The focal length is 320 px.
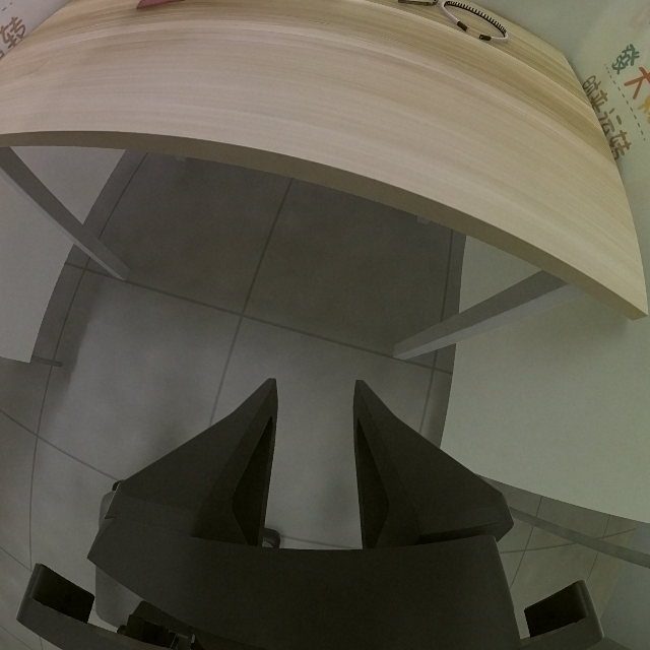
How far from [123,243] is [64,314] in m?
0.319

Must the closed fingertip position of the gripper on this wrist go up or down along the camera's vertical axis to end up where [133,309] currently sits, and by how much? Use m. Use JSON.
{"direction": "up", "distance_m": 0.074}

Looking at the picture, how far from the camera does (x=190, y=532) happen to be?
4.1 centimetres

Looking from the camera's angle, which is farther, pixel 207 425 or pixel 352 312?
pixel 352 312

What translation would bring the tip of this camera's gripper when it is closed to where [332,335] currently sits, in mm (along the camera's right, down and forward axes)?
(26, 5, 815)

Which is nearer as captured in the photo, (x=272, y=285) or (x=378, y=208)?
(x=272, y=285)

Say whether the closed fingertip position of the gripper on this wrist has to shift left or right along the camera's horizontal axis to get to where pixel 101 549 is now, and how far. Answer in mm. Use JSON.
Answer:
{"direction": "left", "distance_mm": 34}

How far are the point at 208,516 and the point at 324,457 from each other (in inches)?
34.56

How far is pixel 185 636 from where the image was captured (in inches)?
17.93

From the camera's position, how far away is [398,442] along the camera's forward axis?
0.071 metres

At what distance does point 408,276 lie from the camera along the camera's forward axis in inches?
39.82

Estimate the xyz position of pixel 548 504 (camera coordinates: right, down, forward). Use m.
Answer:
(0.866, 0.693, 0.901)

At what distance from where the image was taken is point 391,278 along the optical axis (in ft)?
3.286

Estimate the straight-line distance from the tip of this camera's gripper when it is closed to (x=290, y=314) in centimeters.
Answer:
82.0

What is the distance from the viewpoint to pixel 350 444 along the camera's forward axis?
34.45 inches

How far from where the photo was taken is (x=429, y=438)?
90.6 centimetres

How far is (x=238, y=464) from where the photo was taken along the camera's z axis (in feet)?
0.222

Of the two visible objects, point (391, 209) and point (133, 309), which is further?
point (391, 209)

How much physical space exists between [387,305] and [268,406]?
0.908m

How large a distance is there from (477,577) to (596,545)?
1.746ft

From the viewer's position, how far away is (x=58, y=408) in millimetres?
768

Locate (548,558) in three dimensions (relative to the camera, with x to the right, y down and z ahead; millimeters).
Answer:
(919, 957, 849)

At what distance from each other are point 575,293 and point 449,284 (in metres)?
0.729

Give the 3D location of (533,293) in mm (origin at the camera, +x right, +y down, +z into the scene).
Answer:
(279, -43, 368)

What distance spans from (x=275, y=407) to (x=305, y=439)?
2.624 ft
